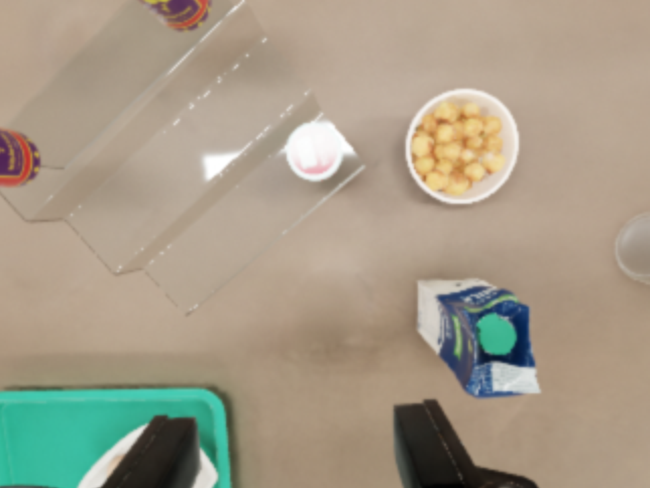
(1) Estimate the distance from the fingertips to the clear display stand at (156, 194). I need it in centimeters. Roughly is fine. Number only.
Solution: 37
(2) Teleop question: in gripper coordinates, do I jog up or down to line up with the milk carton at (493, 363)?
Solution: down
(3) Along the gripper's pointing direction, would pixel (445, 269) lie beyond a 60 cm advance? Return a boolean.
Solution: false
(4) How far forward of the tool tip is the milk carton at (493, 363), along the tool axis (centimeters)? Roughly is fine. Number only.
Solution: 22
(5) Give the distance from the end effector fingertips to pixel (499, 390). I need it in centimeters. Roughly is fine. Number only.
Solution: 28
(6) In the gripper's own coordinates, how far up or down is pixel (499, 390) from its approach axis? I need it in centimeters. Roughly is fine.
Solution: down 8
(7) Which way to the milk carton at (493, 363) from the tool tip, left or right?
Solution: right
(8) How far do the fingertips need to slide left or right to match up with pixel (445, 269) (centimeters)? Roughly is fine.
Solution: right 16
